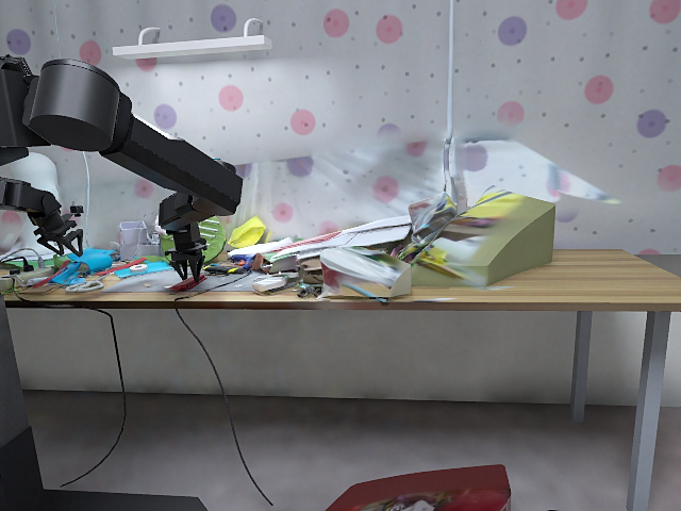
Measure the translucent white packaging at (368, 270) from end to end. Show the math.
Actual size ≈ 22.4 cm
Endpoints: (322, 273), (411, 269)
Size in pixels = √((411 - 322)² + (273 - 269)²) = 89 px
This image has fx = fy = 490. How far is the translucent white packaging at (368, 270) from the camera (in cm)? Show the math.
Depth = focal length × actual size / size in pixels = 490 × 22.4 / 89 = 123.3 cm
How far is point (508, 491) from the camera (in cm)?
132.3
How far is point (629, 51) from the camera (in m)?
1.541
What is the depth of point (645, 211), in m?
1.635
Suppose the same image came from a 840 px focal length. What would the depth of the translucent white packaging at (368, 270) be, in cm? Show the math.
Depth = focal length × actual size / size in pixels = 840 × 22.4 / 89 = 211.4 cm
